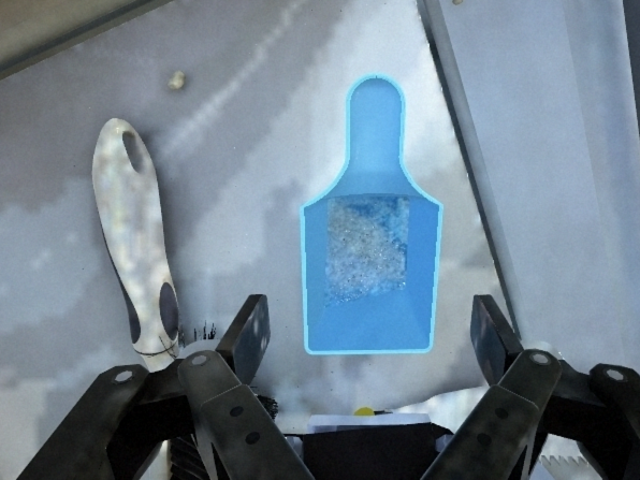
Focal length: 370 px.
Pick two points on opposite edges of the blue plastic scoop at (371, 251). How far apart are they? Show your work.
Physical size ≈ 12.8 cm
Edges: (371, 73), (371, 354)
Size in pixels = 354 - 73 = 281 px
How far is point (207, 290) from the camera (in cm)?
21.4
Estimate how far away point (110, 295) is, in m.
0.216
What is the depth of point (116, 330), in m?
0.224
